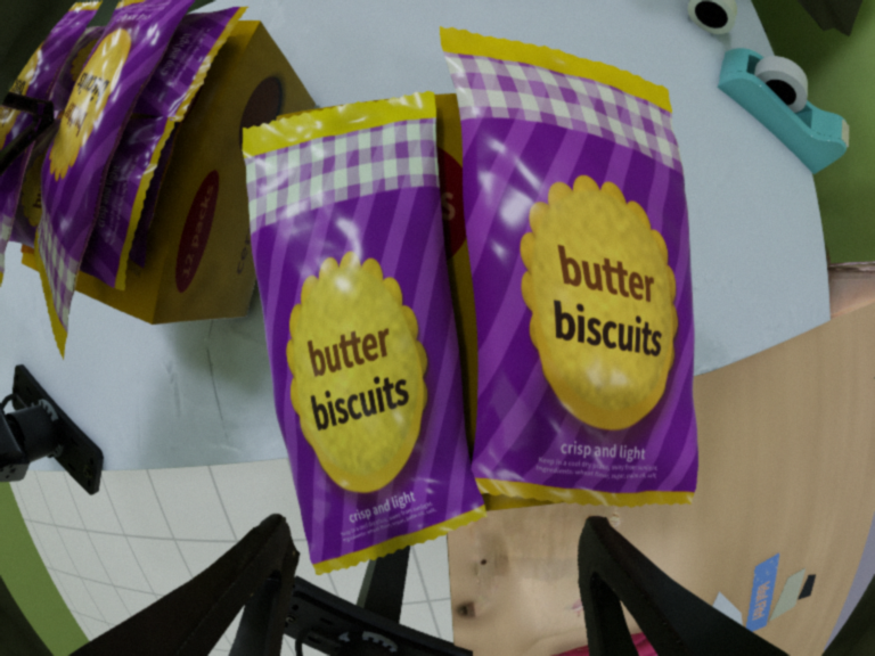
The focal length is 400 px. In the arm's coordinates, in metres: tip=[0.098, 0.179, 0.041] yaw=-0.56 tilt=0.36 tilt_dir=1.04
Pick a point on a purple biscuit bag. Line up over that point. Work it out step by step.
Purple biscuit bag: at (376, 359)
Going straight down, the gripper lands at: (438, 471)
Offset right in the picture ≈ -0.020 m
Offset up in the picture ≈ 0.042 m
Picture right, in the arm's axes = (cos(yaw), sin(yaw)) = (cos(-0.56), sin(-0.56)) = (0.847, -0.531)
Picture up, in the arm's axes = (-sin(yaw), cos(yaw)) = (0.531, 0.847)
Move = offset right · picture right + offset up · picture up = -0.020 · (0.847, -0.531) + 0.042 · (0.531, 0.847) = (0.005, 0.046) m
New position = tip + move = (0.098, 0.179) + (0.005, 0.046) = (0.103, 0.225) m
Distance to move = √(0.005² + 0.046²) = 0.046 m
Lined up to begin with (within 0.02 m)? 0.046 ≥ 0.02, so no
